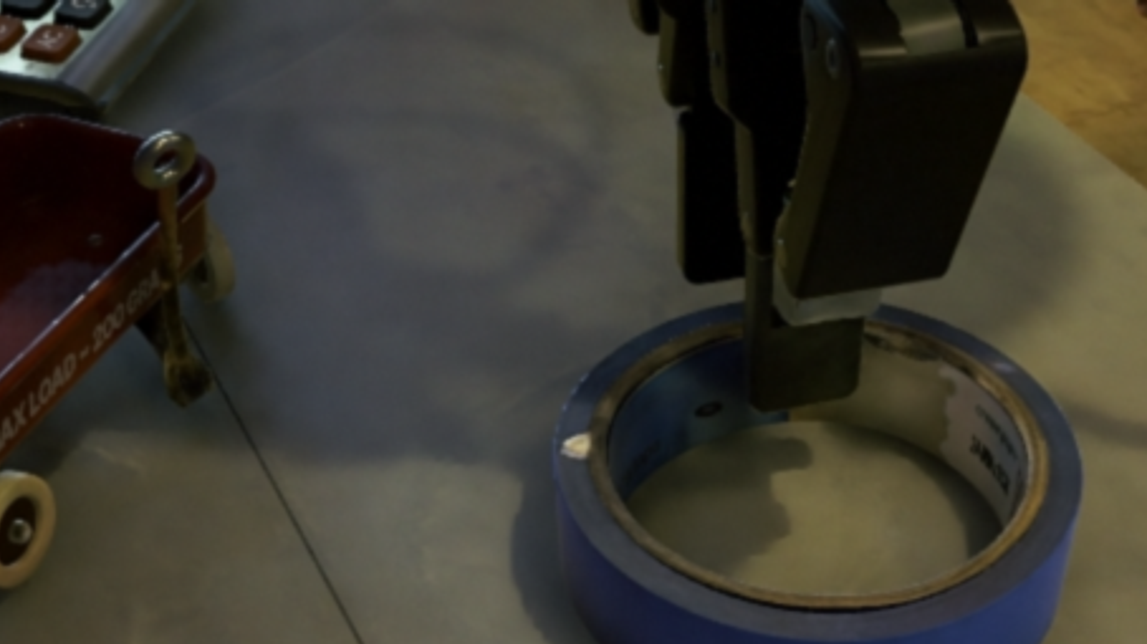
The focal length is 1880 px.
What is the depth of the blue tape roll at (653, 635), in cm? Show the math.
Real size: about 8.9 cm
Edges: (558, 517), (1076, 526)
Size in pixels = sqrt((1076 - 558)^2 + (526 - 517)^2) = 518 px
Distance from the camera = focal length * real size / size in pixels = 1880 * 8.9 / 518 = 32.3 cm
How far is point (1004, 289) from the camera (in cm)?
42.3
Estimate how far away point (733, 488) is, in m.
0.366
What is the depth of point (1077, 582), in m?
0.351
